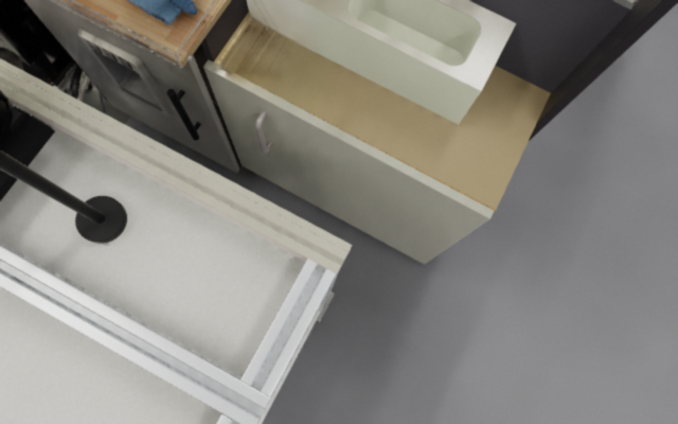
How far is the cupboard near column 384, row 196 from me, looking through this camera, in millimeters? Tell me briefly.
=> Depth: 804 mm.
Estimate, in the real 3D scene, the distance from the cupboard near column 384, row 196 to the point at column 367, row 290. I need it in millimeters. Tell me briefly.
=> About 330 mm.
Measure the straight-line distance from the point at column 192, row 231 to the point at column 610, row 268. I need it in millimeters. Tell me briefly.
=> ~936 mm
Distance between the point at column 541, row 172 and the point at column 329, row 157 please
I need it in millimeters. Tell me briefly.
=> Roughly 626 mm in a straight line.
